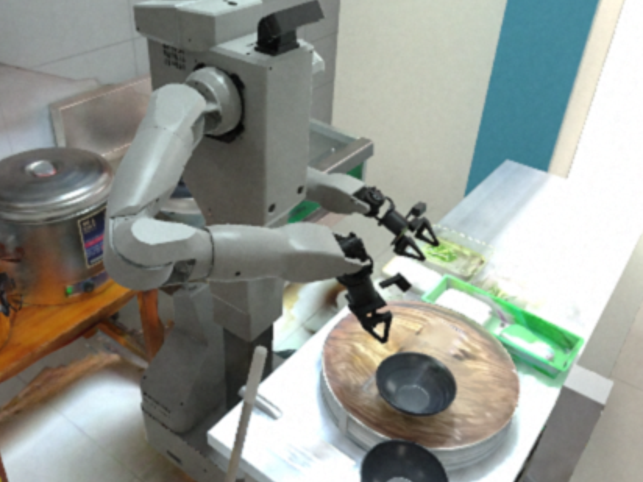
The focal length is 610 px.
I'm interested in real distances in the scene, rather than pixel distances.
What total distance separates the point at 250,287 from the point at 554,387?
0.841m

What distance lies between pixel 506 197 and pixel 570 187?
294 millimetres

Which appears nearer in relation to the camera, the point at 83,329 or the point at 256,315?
the point at 256,315

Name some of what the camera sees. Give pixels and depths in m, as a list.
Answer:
- green plastic tray [561,361]: 1.654 m
- black bowl [389,474]: 1.302 m
- urn lid [28,200]: 1.808 m

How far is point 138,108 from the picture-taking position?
8.216ft

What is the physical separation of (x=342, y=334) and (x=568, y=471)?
0.619m

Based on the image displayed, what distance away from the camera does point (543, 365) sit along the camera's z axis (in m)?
1.593

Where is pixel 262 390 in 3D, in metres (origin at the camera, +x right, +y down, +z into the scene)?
(-0.145, 0.370, 1.513)

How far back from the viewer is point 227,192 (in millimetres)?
1565

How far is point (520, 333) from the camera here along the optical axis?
1685 millimetres

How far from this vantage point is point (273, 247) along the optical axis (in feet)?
3.693

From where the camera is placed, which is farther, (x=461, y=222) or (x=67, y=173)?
(x=461, y=222)

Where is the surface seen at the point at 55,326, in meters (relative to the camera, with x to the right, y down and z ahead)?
(-0.847, 0.273, 1.921)

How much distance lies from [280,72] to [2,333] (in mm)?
1198

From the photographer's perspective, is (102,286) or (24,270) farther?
(102,286)

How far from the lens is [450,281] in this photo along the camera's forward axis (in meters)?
1.834

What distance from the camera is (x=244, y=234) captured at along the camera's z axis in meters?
1.100

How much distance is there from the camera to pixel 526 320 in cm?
172.3
